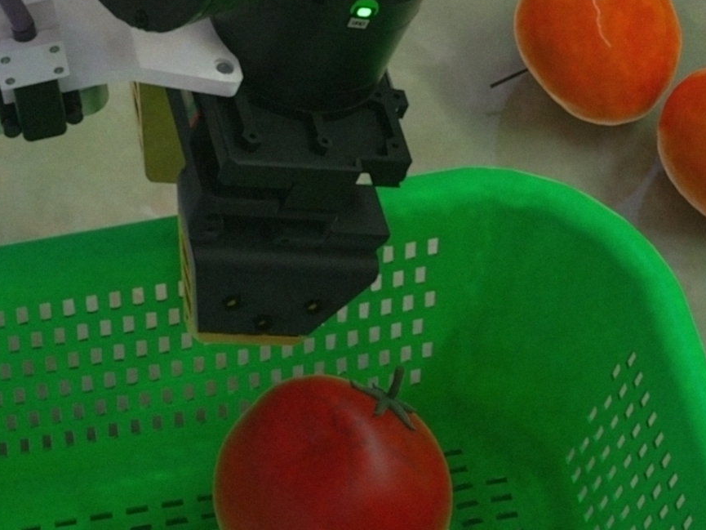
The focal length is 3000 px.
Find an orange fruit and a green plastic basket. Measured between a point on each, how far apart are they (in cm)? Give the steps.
Orange fruit: at (605, 6), depth ≈ 103.7 cm
Green plastic basket: at (580, 313), depth ≈ 94.6 cm
Difference in the image plane ≈ 10.2 cm
Depth difference = 103.7 - 94.6 = 9.1 cm
Distance = √(difference in the image plane² + depth difference²) = √(10.2² + 9.1²) = 13.7 cm
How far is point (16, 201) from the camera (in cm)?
105.4
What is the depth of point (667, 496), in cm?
90.3
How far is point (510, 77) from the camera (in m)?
1.077
